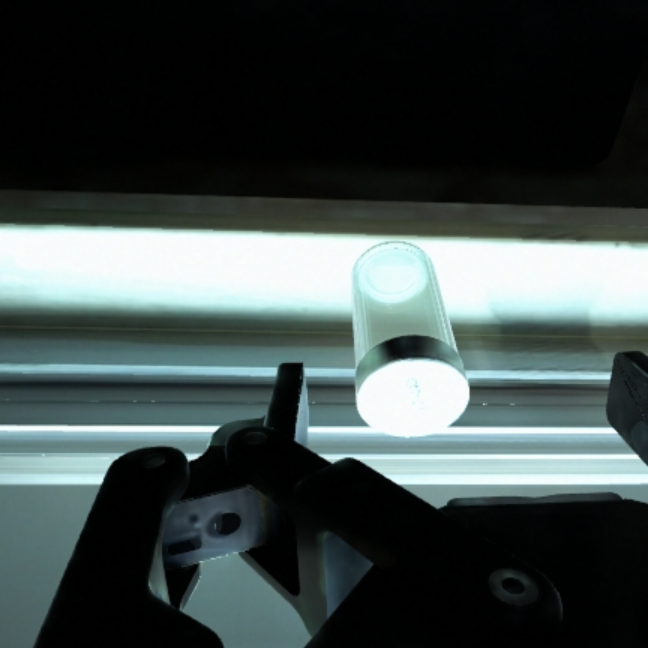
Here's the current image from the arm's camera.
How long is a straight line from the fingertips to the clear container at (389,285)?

~80 mm.

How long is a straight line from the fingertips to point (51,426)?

~205 mm.

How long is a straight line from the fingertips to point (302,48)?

~314 mm.

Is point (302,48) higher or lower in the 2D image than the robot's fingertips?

Higher.

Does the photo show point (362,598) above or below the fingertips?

Below.

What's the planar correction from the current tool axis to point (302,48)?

Left: 56 mm and up: 118 mm.

